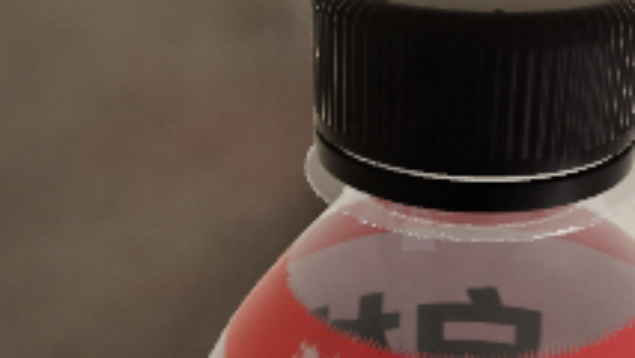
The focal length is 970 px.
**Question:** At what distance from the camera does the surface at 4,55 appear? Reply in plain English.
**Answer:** It's about 11.6 centimeters away.

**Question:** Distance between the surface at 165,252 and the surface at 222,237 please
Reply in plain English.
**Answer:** Looks like 0.8 centimeters.

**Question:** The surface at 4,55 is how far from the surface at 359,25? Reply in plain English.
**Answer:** Roughly 5.1 centimeters in a straight line.

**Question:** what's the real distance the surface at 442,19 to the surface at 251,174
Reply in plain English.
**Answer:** I'd say 5.9 centimeters.

